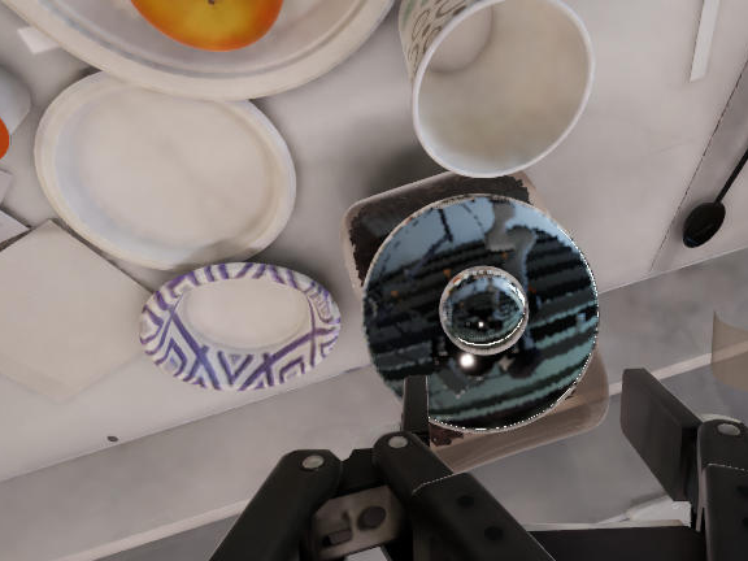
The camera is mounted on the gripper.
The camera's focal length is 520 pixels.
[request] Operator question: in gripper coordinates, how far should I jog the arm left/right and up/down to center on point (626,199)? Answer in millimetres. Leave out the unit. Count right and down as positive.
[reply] 152, -35
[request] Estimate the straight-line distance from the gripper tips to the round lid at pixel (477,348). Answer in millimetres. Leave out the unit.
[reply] 79
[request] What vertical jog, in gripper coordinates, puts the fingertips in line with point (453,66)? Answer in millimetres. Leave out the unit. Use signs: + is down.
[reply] -129
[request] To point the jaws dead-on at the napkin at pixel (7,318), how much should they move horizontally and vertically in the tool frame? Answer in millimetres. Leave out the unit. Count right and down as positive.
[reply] -336, 44
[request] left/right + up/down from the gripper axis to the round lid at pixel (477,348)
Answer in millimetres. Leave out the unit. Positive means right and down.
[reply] -5, 16
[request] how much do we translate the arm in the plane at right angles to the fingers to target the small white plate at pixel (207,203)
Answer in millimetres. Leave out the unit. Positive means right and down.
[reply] -181, -41
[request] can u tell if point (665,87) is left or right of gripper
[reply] right
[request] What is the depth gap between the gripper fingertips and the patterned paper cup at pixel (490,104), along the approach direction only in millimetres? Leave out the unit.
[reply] 167
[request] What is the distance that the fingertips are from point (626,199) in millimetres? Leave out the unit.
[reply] 344
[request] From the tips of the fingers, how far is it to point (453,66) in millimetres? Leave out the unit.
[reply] 241
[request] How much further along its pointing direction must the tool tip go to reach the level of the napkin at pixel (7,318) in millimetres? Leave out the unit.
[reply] 218
